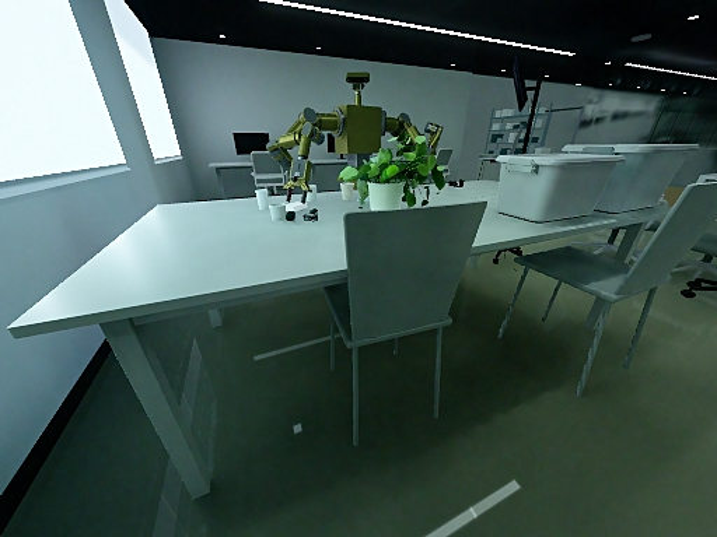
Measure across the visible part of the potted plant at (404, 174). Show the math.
Physical size ≈ 38.6 cm
Edge pixels: (360, 203), (434, 155)
Size in the image = √((434 - 360)² + (203 - 155)²) = 88 px
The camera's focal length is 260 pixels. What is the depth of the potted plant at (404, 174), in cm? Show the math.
Distance from the camera = focal length · physical size / size in the image = 260 · 38.6 / 88 = 114.0 cm
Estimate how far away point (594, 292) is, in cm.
105.0
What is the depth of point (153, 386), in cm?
64.8
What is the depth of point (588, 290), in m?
1.067
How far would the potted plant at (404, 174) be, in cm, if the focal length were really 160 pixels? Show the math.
Distance from the camera = focal length · physical size / size in the image = 160 · 38.6 / 88 = 70.2 cm
